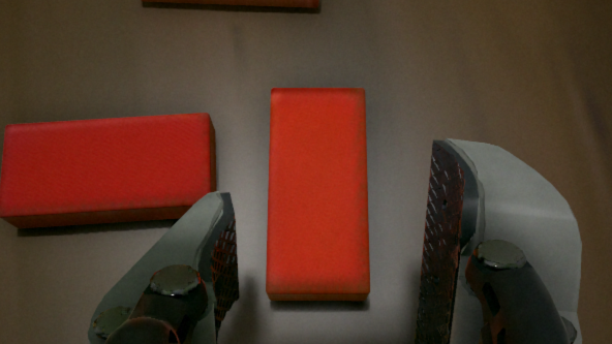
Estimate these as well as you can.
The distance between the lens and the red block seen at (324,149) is 19 cm.
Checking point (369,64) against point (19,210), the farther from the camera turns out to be point (369,64).
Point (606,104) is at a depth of 21 cm.
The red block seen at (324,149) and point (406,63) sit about 5 cm from each other.
